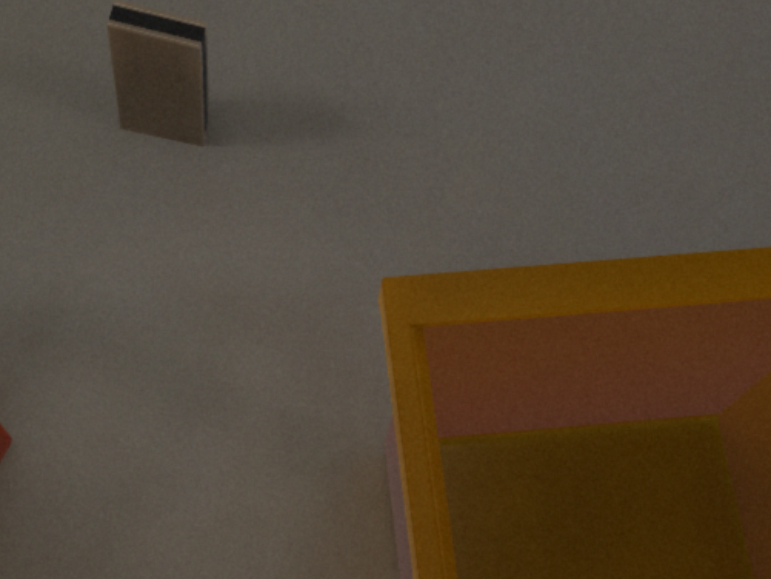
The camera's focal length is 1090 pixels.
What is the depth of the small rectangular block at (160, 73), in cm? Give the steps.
Real size ≈ 3.8 cm
Edges: (113, 73), (207, 73)
Size in pixels = 207 - 113 = 94 px
Distance = focal length × real size / size in pixels = 1090 × 3.8 / 94 = 44.1 cm
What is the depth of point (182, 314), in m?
0.43
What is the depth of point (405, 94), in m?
0.47
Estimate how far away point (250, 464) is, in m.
0.41
